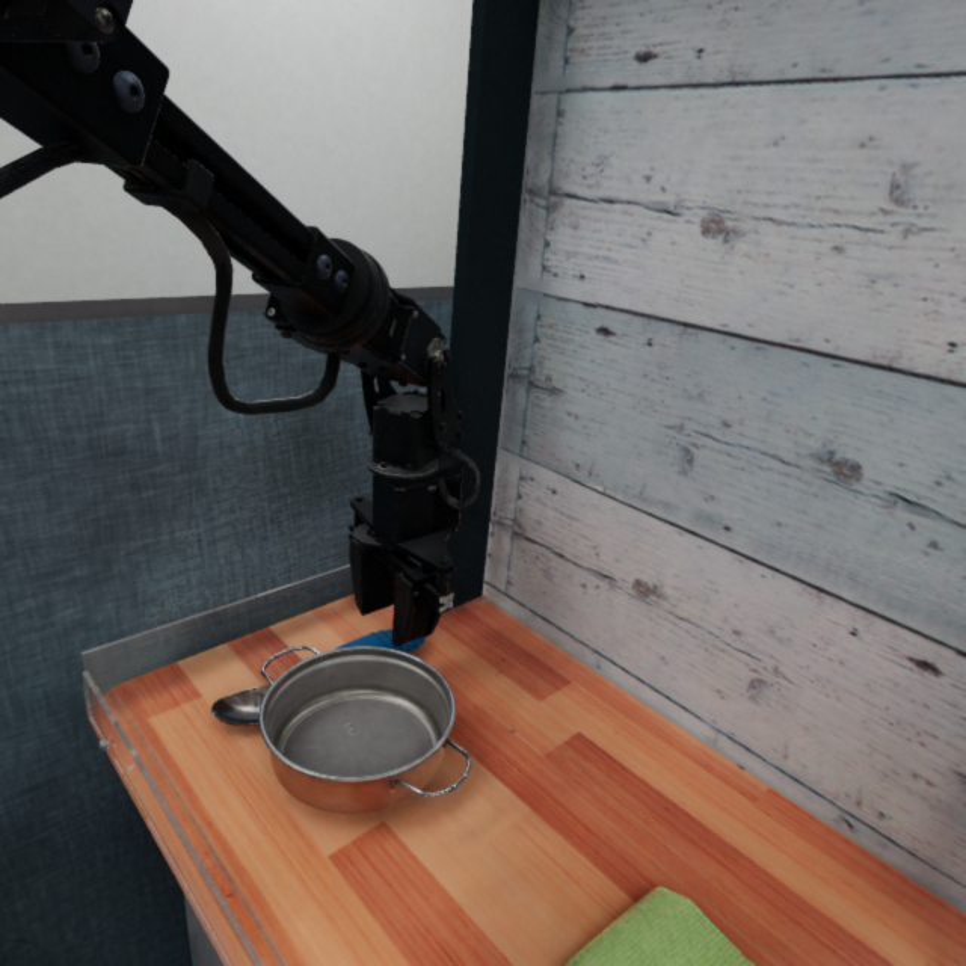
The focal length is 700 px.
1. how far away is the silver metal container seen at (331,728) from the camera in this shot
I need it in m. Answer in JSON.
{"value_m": 0.384}
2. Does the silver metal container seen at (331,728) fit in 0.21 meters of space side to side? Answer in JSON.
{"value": true}
